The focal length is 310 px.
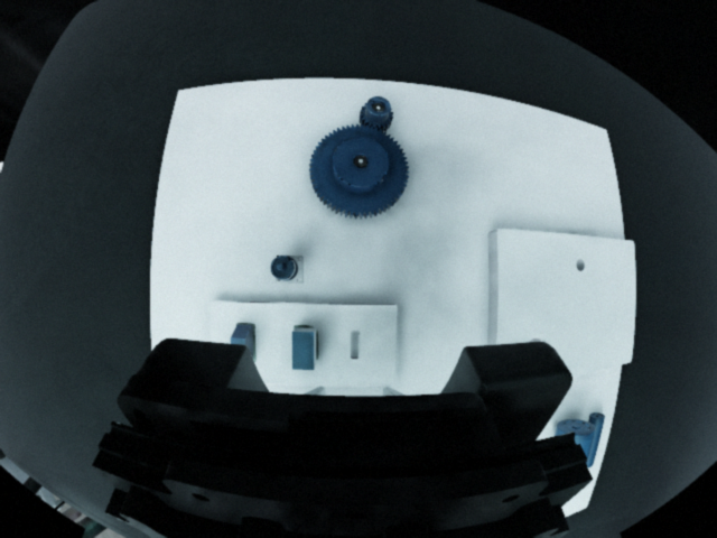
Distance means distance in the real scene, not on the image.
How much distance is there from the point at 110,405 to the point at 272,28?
34.0 cm

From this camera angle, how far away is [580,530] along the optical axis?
203mm

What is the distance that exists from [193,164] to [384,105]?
0.136 metres

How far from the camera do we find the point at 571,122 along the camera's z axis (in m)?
0.214

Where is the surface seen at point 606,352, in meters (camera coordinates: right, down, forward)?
(0.198, 0.067, 0.190)

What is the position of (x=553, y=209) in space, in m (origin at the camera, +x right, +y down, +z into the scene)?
(0.150, -0.046, 0.207)

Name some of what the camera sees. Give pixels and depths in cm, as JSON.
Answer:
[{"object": "small blue gear", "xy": [374, 116], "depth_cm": 18.1}, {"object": "dark blue flanged cylinder", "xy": [281, 269], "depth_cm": 15.8}, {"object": "large blue gear", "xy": [379, 195], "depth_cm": 18.7}]

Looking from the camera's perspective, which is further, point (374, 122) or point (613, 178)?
point (613, 178)

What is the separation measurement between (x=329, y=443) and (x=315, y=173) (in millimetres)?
171

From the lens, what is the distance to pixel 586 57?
23.1cm

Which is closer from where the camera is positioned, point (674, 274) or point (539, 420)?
point (539, 420)

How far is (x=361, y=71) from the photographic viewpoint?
20.9cm

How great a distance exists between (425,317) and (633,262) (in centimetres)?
19.6

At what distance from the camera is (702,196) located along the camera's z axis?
9.42 inches

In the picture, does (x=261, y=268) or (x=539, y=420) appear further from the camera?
(x=261, y=268)

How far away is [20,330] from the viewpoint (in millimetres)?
175

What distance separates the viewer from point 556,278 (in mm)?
190

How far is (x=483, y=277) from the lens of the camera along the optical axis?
20.0 centimetres
